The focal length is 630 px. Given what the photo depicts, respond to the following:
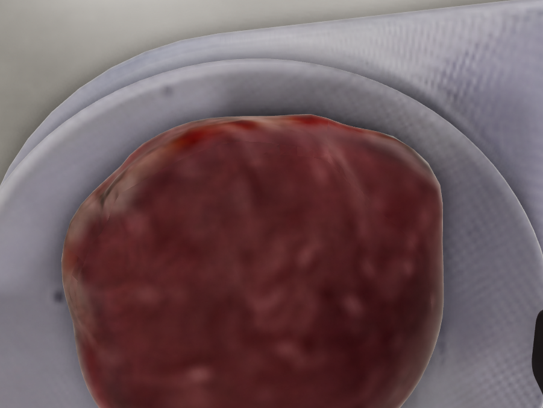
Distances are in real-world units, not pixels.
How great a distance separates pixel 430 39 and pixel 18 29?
0.338 ft

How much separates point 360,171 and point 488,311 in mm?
57

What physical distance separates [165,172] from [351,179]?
3.1 cm

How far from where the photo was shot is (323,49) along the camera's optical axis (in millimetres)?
142

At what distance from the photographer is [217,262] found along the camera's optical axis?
3.75 inches

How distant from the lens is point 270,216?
3.84 inches

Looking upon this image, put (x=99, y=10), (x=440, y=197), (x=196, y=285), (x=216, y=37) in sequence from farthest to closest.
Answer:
(x=99, y=10) > (x=216, y=37) > (x=440, y=197) > (x=196, y=285)

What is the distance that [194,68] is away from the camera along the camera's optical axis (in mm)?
130

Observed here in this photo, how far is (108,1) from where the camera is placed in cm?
16.2

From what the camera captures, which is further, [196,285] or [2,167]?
[2,167]

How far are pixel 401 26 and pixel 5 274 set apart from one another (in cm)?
10.3

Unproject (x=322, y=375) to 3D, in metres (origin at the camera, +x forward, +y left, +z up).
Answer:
(0.101, -0.008, -0.027)

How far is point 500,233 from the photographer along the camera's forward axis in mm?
141

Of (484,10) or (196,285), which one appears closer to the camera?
(196,285)

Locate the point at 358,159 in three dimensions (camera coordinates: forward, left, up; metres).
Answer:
(0.113, -0.016, 0.008)

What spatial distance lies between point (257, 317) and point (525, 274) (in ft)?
0.250

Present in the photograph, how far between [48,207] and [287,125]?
2.28 inches

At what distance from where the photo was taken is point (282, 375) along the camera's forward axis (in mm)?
99

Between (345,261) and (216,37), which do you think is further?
(216,37)

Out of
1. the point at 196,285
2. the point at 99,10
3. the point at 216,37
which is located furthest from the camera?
the point at 99,10

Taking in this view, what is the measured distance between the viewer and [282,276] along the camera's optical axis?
0.098 meters

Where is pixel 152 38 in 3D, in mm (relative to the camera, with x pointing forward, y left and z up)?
(165, 31, 43)

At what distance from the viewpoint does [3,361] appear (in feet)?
0.467
